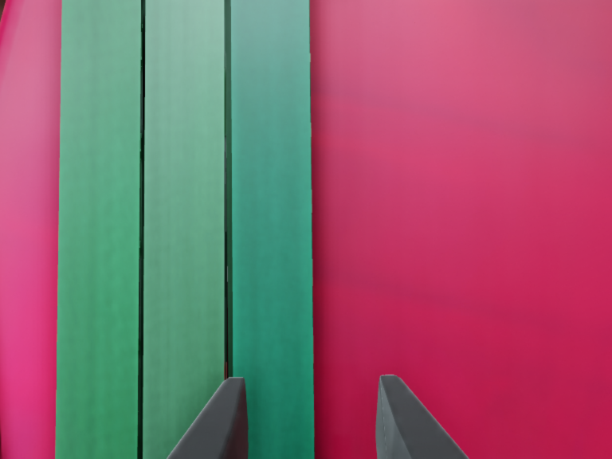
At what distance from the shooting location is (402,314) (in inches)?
5.53

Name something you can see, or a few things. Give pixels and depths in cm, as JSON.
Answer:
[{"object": "green strip", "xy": [83, 347], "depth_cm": 12.6}]

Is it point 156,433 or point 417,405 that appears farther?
point 156,433

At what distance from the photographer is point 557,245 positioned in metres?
0.142

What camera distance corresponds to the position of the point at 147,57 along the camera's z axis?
129 millimetres

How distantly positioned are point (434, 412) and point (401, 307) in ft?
0.077

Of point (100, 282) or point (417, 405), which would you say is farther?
point (100, 282)

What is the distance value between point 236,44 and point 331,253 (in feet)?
0.157

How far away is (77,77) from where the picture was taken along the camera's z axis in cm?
12.9

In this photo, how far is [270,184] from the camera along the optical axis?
0.421 ft

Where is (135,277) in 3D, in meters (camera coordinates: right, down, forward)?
(-0.033, 0.009, 0.127)

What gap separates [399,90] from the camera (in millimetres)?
143

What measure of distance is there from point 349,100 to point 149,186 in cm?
4.7

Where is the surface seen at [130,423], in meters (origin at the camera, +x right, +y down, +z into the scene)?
(-0.034, 0.037, 0.126)

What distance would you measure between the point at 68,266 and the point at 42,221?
0.064 ft

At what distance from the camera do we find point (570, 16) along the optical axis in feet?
0.473

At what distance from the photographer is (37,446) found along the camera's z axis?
0.454 feet
